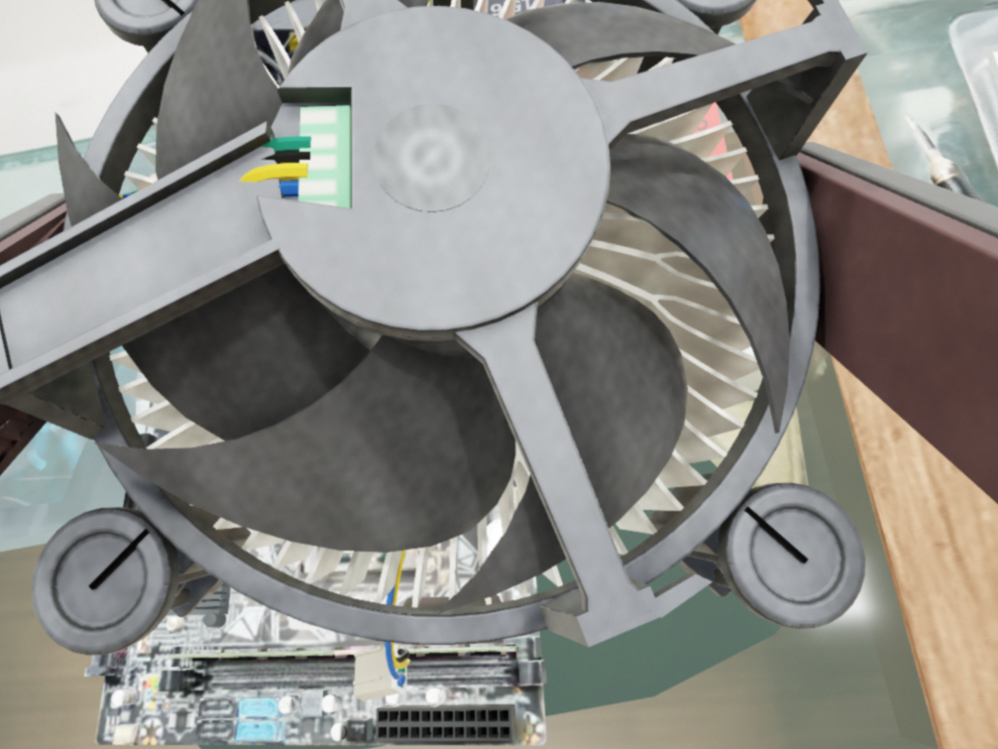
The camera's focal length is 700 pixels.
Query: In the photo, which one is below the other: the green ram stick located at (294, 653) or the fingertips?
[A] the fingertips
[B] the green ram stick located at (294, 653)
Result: B
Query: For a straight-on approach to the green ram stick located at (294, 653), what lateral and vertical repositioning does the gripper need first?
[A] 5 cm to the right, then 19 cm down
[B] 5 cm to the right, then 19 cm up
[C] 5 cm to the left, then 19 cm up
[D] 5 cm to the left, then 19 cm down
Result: D
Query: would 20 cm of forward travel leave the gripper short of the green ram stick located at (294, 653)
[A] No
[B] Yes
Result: A
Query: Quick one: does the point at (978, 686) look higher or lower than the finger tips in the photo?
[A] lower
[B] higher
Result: A
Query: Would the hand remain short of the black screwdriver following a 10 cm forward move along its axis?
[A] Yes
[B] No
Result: A
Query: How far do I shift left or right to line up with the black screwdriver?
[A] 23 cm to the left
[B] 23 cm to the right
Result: B
